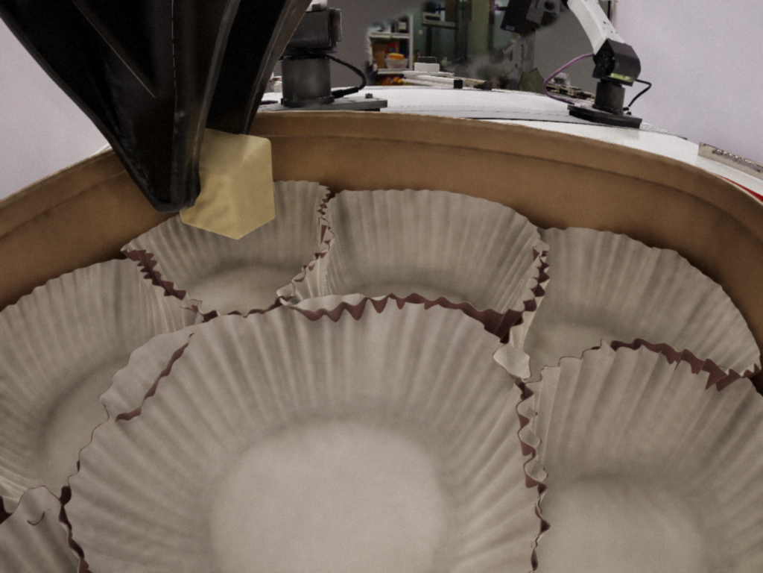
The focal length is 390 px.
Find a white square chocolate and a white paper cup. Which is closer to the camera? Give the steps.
White square chocolate: at (234, 173), depth: about 8.8 cm
White paper cup: at (451, 271), depth: about 13.2 cm
Comparison: 8.8 < 13.2
Closer to the camera: white square chocolate
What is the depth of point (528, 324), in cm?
8.1
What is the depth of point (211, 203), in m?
0.094
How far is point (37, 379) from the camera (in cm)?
7.7
